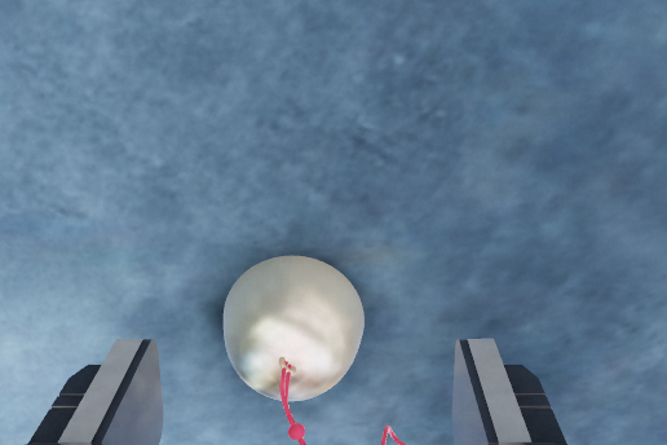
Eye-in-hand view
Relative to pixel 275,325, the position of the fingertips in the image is lower.
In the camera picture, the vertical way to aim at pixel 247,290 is up.
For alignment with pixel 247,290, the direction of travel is left.
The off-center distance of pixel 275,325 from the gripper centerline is 0.6 cm left.
